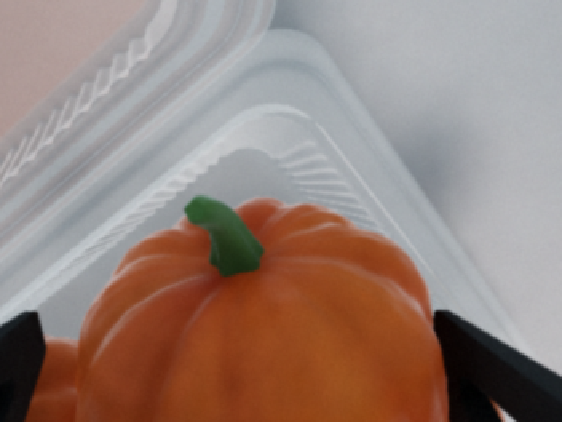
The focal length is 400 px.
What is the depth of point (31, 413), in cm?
10.4
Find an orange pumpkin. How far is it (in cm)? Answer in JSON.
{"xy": [307, 336], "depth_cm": 7.2}
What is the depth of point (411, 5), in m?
0.122
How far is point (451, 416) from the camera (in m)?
0.093
